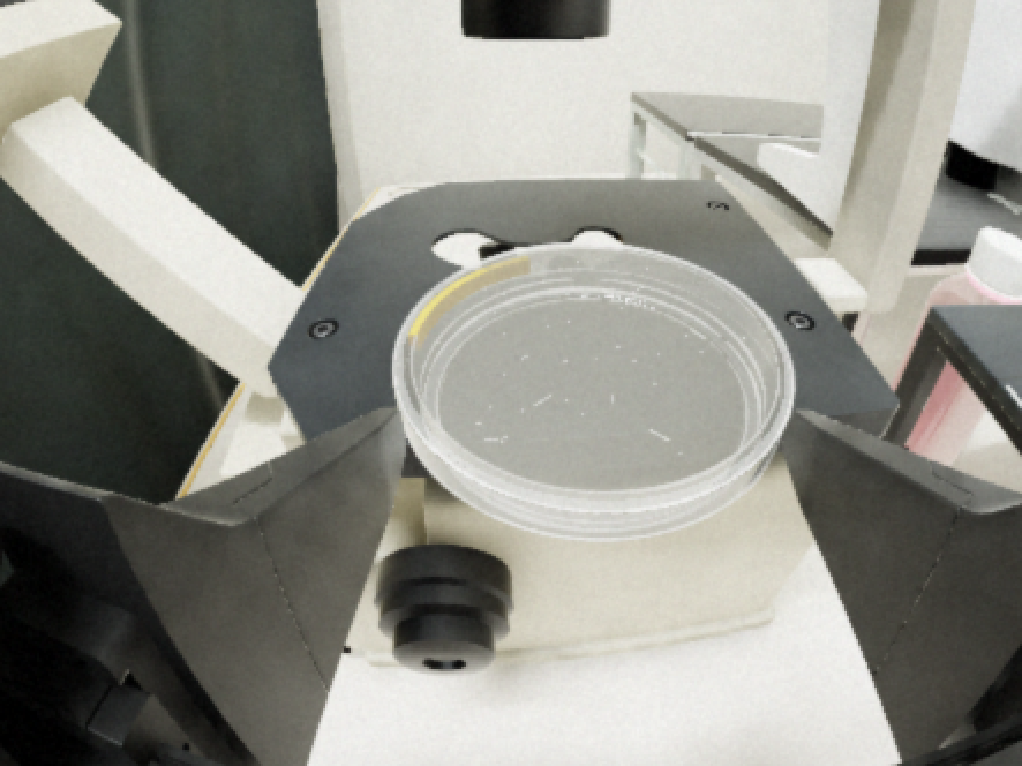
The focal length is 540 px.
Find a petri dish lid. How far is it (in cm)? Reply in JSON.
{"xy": [660, 430], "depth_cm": 10.3}
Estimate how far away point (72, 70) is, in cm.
13.9
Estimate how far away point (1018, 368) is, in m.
0.169
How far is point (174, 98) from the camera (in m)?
0.376
